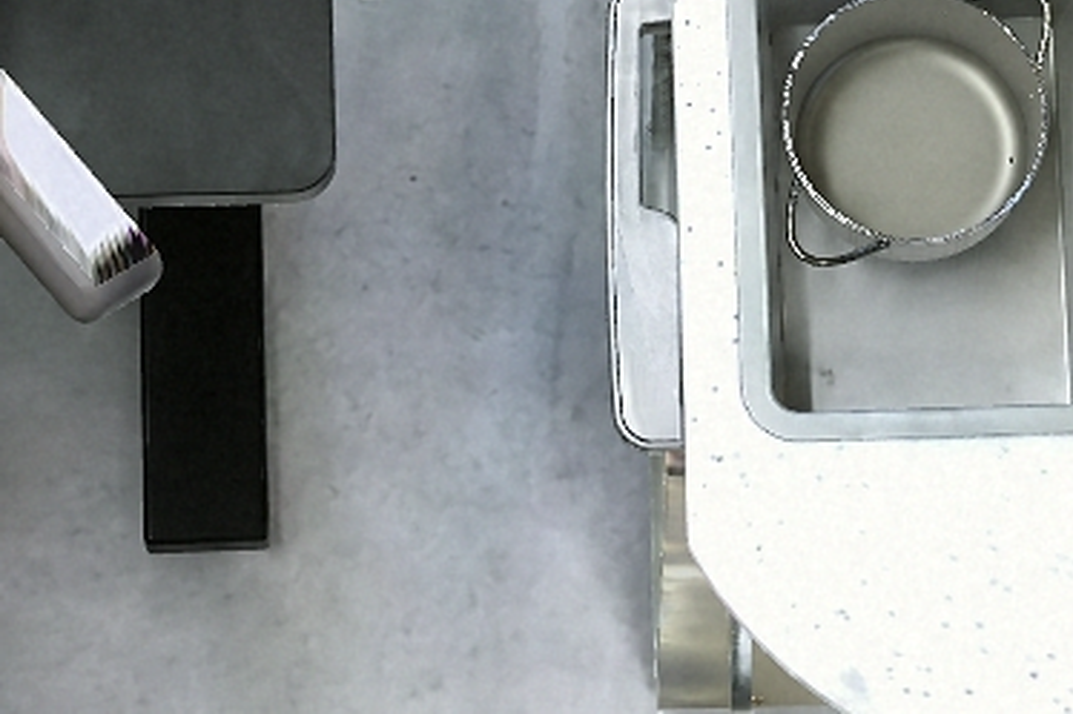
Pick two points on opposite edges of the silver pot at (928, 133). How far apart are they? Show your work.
Actual size ≈ 13.1 cm
Edges: (783, 131), (1049, 118)
Size in pixels = √((1049 - 783)² + (131 - 118)²) = 266 px
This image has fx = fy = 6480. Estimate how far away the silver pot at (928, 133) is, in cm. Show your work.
Depth = focal length × actual size / size in pixels = 6480 × 13.1 / 266 = 319.1 cm
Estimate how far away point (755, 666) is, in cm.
351.3
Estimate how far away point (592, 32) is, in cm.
373.4
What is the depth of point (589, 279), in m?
3.690
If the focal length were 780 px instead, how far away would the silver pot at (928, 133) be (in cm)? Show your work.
Depth = focal length × actual size / size in pixels = 780 × 13.1 / 266 = 38.4 cm
